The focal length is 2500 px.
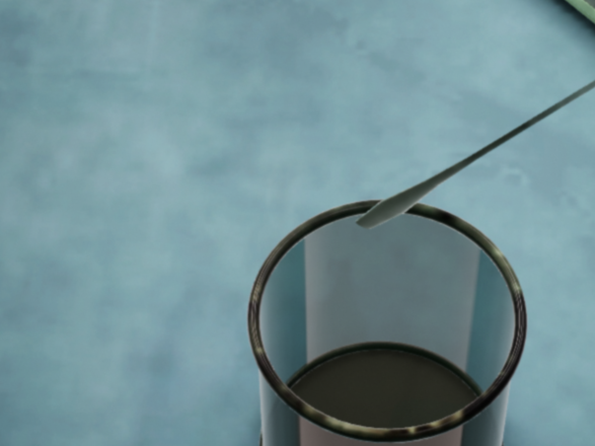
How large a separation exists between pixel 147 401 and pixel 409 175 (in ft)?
0.444

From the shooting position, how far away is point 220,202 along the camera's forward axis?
932 mm

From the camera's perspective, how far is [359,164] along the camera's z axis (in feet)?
3.087

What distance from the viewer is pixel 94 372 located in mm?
893

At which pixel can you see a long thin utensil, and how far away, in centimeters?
[394,203], 76.7 centimeters

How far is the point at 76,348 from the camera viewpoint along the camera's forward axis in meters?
0.899

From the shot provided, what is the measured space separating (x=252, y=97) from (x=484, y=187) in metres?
0.097

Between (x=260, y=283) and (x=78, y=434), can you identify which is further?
(x=78, y=434)

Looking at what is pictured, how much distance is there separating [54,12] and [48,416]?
181 millimetres

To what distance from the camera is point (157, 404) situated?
0.886 meters

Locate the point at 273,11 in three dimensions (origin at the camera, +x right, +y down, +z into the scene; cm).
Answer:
(-0.9, -8.3, 98.1)

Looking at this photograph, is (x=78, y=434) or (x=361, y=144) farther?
(x=361, y=144)

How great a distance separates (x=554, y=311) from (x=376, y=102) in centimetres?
11.3

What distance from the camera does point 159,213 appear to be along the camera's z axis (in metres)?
0.930

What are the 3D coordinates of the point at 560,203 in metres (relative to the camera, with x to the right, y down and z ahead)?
(0.098, -0.007, 0.930)

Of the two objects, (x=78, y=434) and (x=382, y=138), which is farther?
(x=382, y=138)

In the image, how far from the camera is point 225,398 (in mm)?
887

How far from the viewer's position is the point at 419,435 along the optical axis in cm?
77.3
